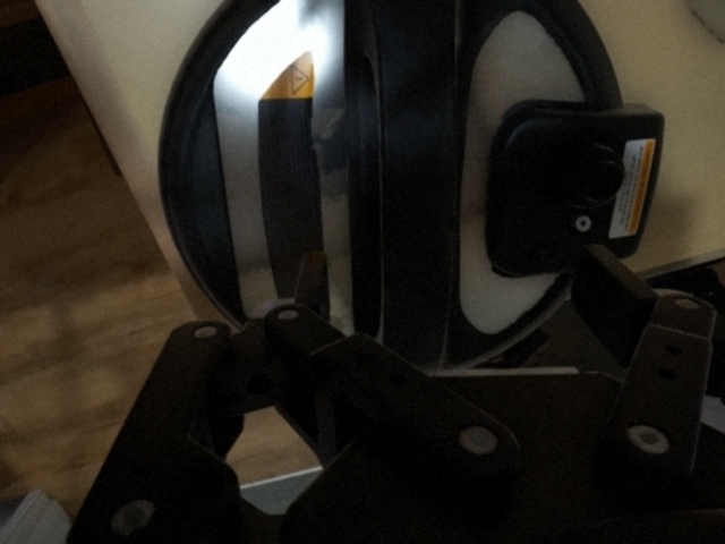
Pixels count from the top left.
<question>Tell me how far into the scene point (335,321) sits, measured from the camera. [millimeters] Answer in a sentence.</question>
<answer>From the lens, point (335,321) is about 292 millimeters away.</answer>
<question>nearer the camera? point (84,53) or point (322,282)
Answer in a sentence.</question>
<answer>Of point (84,53) and point (322,282), nearest the camera position is point (322,282).</answer>
<question>Give the 3D distance separating point (322,282) and point (350,290). [millimeters] Answer in a sentence.</question>
<answer>As the crow flies, point (322,282) to point (350,290) is 145 millimeters.</answer>
<question>Which is farther from the spot the photo was taken from, point (420,132) or point (683,39)? Answer in a sentence.</question>
<answer>Out of point (420,132) and point (683,39), the one further from the camera is point (683,39).</answer>
<question>Q: distance between point (84,53) and point (683,39)? [millimeters] Answer in a sentence.</question>
<answer>Measured in 3D, the distance from point (84,53) to point (683,39) is 338 millimeters.</answer>
<question>How much distance lies between point (335,321) and point (420,132), point to point? [millimeters] Answer in a sentence.</question>
<answer>A straight line from point (335,321) to point (420,132) would be 131 millimeters long.</answer>
